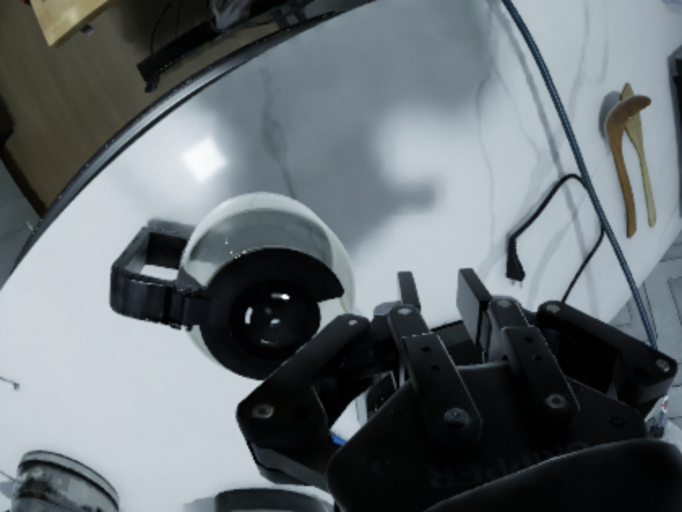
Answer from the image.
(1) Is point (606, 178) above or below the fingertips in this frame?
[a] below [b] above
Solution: b
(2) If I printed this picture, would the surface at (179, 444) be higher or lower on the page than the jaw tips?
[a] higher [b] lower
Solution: b
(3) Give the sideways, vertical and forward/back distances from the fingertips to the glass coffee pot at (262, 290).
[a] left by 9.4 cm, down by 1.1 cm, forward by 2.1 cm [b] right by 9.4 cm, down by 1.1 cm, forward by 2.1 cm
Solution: a
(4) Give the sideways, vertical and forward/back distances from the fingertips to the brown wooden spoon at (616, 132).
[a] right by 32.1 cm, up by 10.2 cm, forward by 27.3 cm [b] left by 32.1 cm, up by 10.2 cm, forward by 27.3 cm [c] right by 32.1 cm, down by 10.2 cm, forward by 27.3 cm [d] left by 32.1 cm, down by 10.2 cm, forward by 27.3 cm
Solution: a
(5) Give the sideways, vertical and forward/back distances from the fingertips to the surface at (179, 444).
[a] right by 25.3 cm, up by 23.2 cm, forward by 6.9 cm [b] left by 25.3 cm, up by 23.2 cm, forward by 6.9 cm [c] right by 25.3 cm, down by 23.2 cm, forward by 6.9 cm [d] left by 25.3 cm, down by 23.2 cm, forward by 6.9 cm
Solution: d
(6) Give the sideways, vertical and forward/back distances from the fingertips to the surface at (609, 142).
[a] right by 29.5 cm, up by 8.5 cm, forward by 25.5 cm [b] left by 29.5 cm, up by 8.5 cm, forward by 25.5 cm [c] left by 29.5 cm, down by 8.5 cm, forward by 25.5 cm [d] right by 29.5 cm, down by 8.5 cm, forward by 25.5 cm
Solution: a
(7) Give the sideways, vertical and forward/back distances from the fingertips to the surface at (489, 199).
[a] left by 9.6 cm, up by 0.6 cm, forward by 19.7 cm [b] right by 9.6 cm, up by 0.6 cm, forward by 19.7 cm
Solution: b
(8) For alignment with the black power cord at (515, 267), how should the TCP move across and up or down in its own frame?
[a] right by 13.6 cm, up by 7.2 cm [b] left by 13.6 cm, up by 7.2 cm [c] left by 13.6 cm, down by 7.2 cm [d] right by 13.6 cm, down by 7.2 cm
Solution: d
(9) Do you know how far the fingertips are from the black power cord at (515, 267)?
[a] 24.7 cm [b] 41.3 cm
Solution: a
